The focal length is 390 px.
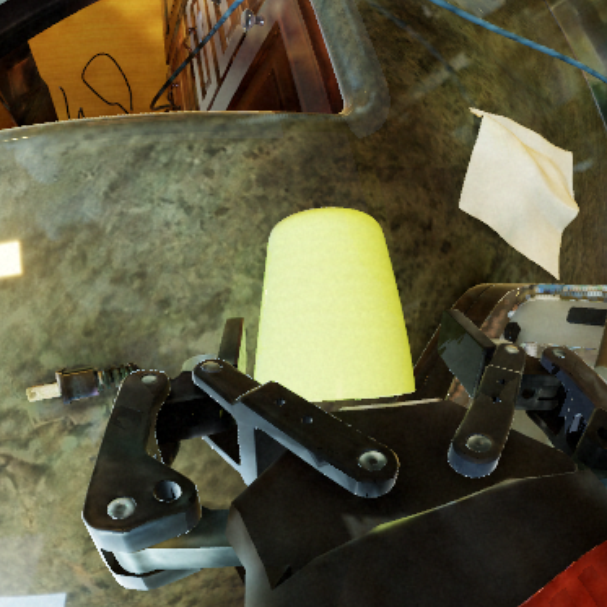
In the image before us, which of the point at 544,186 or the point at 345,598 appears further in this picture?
the point at 544,186

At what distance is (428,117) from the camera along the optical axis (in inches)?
11.19

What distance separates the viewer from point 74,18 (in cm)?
93.0

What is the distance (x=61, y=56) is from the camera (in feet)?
3.006

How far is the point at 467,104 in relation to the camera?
314mm

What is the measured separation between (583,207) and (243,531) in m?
0.546

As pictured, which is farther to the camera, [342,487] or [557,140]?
[557,140]

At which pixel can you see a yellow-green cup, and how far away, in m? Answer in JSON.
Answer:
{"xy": [334, 349], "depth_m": 0.149}

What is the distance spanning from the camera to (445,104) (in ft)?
0.974

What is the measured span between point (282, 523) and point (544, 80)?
2.017ft

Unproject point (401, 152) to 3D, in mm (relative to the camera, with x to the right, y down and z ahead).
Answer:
(74, -109, 265)

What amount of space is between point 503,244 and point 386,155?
0.141 metres

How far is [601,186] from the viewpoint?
0.466 metres

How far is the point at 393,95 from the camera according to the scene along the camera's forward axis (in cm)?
26.9

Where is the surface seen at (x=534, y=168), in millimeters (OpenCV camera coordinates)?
(228, -125, 317)

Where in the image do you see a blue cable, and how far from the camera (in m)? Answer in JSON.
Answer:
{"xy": [578, 64], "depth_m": 0.310}

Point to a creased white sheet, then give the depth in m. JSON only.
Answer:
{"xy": [497, 194], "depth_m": 0.298}

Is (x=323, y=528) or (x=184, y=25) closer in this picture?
(x=323, y=528)

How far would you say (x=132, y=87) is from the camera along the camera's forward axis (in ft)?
3.377

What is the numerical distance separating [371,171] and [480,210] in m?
0.109
